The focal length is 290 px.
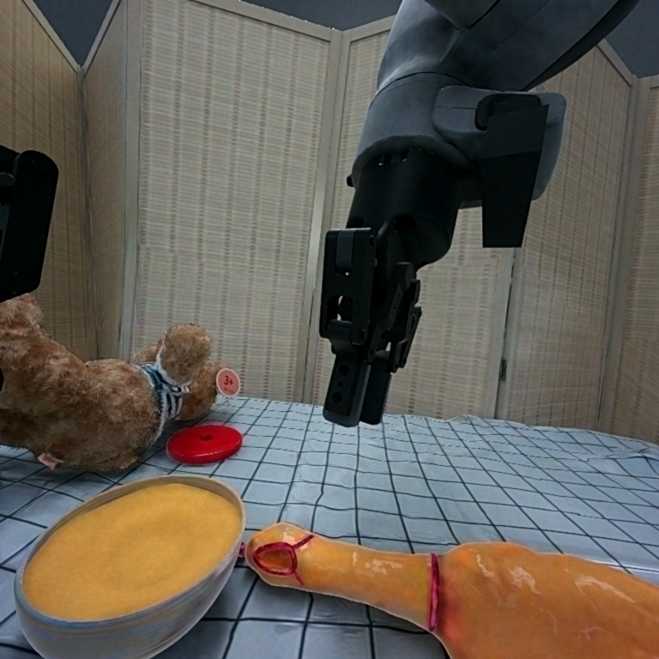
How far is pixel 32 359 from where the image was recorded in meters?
0.251

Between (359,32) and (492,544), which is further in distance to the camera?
(359,32)

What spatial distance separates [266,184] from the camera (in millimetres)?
756

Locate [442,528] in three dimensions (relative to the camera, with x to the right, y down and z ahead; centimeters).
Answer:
(11.1, 19.6, 28.1)

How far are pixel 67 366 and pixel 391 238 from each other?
0.316 meters

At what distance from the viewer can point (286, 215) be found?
0.772 metres

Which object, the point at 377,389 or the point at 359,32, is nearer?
the point at 377,389

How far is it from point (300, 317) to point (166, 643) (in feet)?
2.254

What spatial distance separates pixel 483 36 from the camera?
0.535ft

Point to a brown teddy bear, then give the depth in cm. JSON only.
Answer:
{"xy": [93, 426], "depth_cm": 28.7}

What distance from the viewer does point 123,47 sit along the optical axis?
681mm

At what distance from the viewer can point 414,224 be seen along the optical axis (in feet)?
0.579

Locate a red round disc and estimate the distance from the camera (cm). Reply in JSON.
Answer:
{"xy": [210, 443], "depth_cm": 38.0}

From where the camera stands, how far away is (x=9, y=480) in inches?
11.41

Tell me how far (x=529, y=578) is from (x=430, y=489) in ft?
0.639

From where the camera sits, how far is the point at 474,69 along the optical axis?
0.178 m

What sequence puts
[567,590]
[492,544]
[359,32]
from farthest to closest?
1. [359,32]
2. [492,544]
3. [567,590]

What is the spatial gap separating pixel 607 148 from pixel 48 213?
3.843 feet

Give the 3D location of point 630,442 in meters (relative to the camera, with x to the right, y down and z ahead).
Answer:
(0.577, 0.216, 0.547)
